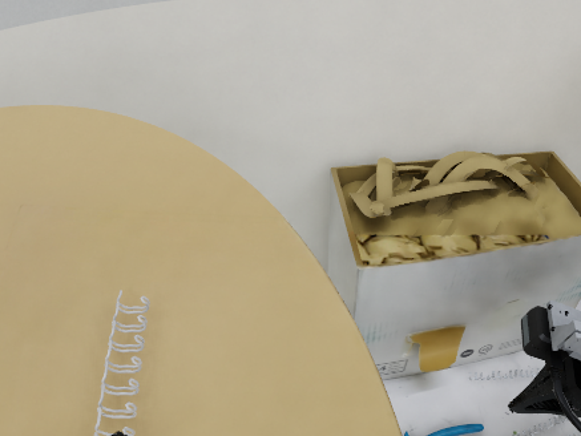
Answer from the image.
Estimate how far from the lens the blue handled pliers @ 477,428 is.
A) 494 mm B) 1084 mm
Answer: A
Could you check if the surface at 342,422 is closer to the camera than 210 mm?
A) No B) Yes
Answer: B
Camera-to-surface at 238,418 range?
A) 132 mm B) 201 mm
Answer: A
From the viewpoint of this shot, is the surface at 483,245 under 190 mm away?
A) No B) Yes
Answer: A
